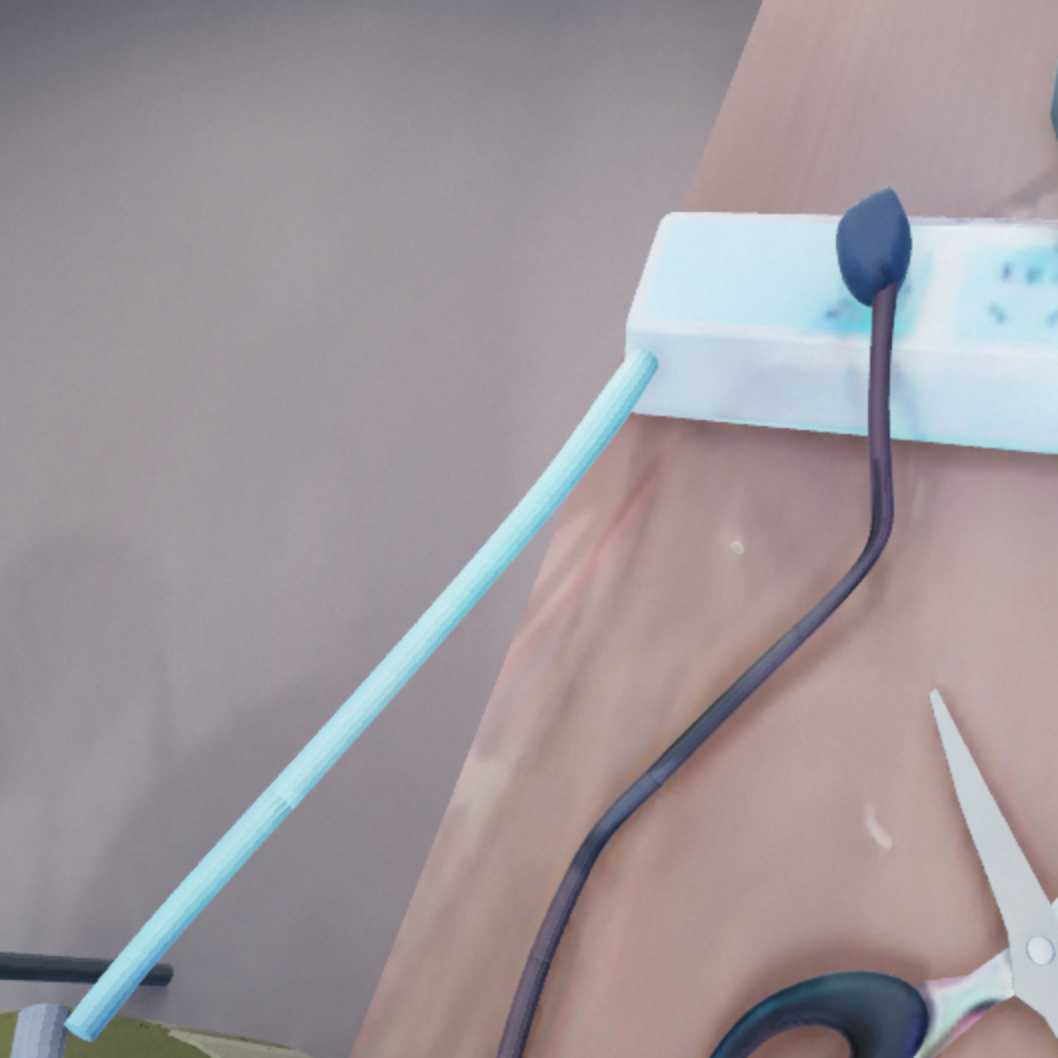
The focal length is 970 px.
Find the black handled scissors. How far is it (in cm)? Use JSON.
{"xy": [881, 1033], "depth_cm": 19.1}
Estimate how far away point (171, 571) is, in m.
1.338
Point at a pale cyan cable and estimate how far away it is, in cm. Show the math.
Position in the image: (461, 601)
Opposite edges: (79, 1035), (655, 358)
Size in pixels = √((655 − 79)² + (1035 − 358)²) = 889 px
Physical size ≈ 19.2 cm
Depth = focal length × physical size ÷ size in pixels = 970 × 19.2 ÷ 889 = 20.9 cm
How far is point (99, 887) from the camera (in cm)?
111.5
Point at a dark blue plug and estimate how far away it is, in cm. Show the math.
Position in the image: (879, 239)
Opposite edges: (838, 266), (909, 231)
Size in pixels = √((909 − 838)² + (266 − 231)²) = 79 px
Physical size ≈ 1.9 cm
Depth = focal length × physical size ÷ size in pixels = 970 × 1.9 ÷ 79 = 23.3 cm
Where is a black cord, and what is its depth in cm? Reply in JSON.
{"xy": [697, 733], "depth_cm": 23.3}
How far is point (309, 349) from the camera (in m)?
1.506
